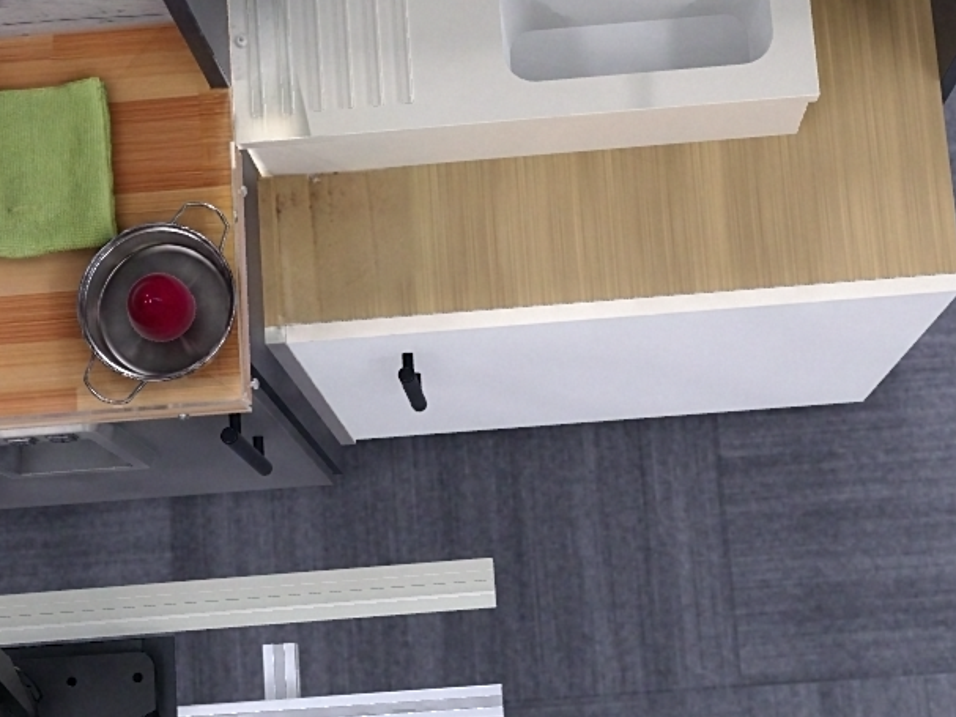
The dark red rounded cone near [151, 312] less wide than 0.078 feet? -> No.
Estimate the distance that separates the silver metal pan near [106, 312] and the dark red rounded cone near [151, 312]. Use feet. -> The silver metal pan near [106, 312] and the dark red rounded cone near [151, 312] sit about 0.2 feet from each other.
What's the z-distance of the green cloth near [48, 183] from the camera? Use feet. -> The distance between the lens and the green cloth near [48, 183] is 4.2 feet.
